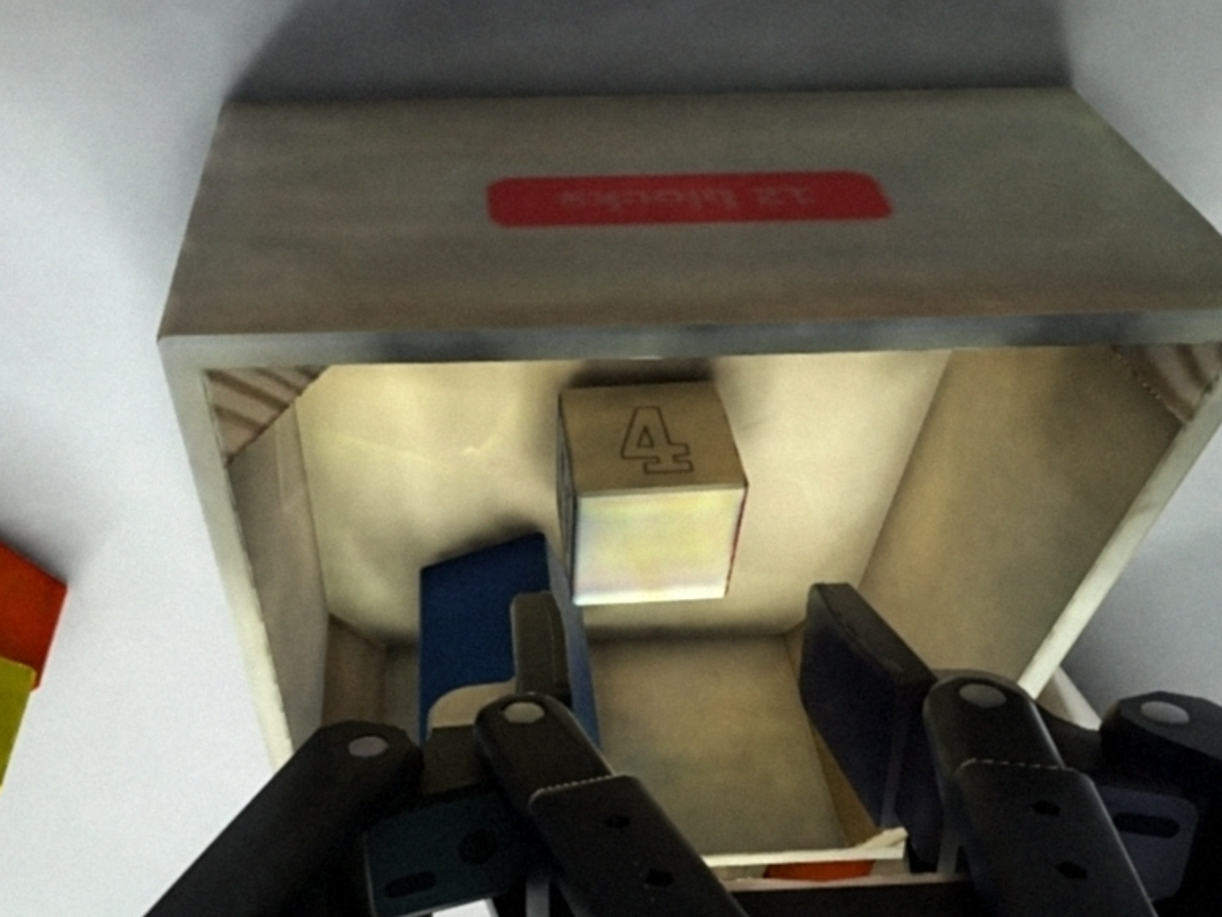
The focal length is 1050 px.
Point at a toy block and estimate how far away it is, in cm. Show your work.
Position in the image: (625, 445)
Opposite edges: (646, 384), (658, 600)
Size in the image = √((658 - 646)² + (600 - 384)²) = 216 px
Physical size ≈ 4.0 cm
Distance from the camera = focal length · physical size / size in the image = 1050 · 4.0 / 216 = 19.4 cm
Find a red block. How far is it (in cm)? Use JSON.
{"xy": [0, 601], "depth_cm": 21.7}
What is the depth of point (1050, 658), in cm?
16.8
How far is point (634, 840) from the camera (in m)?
0.094
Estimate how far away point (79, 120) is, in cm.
16.0
